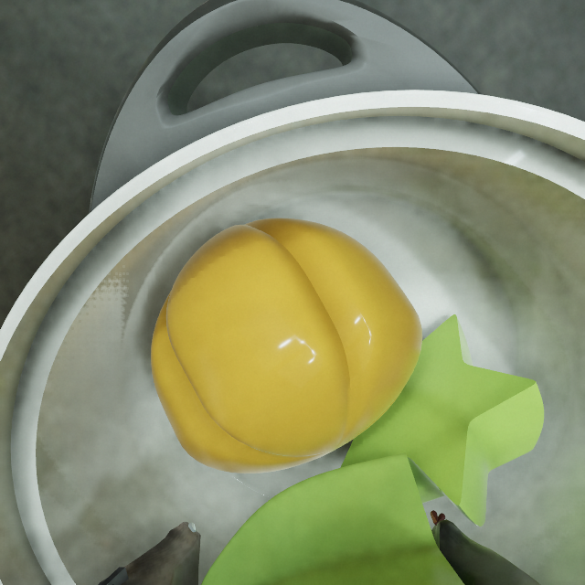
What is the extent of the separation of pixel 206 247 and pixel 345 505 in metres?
0.049

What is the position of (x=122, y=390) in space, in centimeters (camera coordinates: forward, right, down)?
(10.4, -4.0, 2.3)

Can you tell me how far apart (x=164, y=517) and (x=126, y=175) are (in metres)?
0.084

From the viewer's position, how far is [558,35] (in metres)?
0.099

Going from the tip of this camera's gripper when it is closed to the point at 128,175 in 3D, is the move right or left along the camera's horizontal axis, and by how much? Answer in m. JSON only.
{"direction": "left", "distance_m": 0.026}

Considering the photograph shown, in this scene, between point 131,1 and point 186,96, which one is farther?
point 131,1

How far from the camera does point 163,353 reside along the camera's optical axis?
78 mm

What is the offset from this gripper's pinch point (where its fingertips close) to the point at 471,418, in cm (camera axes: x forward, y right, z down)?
(0.3, 3.2, -2.1)

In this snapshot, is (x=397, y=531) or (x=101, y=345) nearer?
(x=397, y=531)

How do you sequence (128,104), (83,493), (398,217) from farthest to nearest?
(398,217), (83,493), (128,104)

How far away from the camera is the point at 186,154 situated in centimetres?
5.1

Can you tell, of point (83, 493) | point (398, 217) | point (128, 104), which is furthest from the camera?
point (398, 217)

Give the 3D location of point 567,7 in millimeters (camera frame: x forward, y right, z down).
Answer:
(98, 61, -63)

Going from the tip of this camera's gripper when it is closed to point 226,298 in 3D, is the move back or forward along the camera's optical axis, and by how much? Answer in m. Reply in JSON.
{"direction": "back", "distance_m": 0.018}

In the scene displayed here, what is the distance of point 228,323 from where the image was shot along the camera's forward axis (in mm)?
66

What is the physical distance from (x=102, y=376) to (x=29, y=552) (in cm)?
3.2

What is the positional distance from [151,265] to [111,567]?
6.0 centimetres

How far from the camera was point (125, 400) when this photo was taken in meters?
0.106

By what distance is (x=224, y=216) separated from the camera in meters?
0.103

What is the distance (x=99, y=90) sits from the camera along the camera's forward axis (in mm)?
104

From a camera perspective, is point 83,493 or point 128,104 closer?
point 128,104

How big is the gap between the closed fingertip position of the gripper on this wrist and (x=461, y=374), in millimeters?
45

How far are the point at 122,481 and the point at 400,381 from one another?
0.218 ft

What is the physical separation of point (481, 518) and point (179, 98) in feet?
0.305

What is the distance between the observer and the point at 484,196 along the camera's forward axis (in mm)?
91

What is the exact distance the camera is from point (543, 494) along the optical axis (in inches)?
4.12

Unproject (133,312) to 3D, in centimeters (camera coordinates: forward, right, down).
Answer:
(10.1, -3.6, 0.4)
